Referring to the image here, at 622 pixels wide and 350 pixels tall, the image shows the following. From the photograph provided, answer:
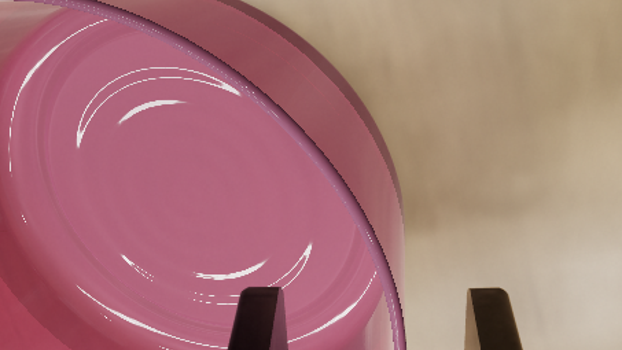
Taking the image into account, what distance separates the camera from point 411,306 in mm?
210

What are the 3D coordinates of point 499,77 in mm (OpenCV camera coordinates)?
(36, -19, 179)

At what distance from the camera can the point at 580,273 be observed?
19.3cm

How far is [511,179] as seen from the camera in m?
0.188

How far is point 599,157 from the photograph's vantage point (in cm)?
18.0

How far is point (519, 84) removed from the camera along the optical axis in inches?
7.02

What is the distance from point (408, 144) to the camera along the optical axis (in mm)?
192

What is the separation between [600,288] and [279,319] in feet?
0.241

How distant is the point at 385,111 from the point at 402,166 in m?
0.012

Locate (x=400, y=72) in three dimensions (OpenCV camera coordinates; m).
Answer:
(0.017, -0.020, 0.185)

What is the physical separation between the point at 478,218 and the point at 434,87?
30mm

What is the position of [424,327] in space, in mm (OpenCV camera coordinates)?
(26, 34, 212)

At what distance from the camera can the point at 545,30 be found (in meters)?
0.172

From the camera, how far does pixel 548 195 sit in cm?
18.7

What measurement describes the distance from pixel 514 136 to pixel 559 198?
0.052 feet

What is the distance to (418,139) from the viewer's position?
0.626 feet

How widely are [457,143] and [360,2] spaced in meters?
0.034
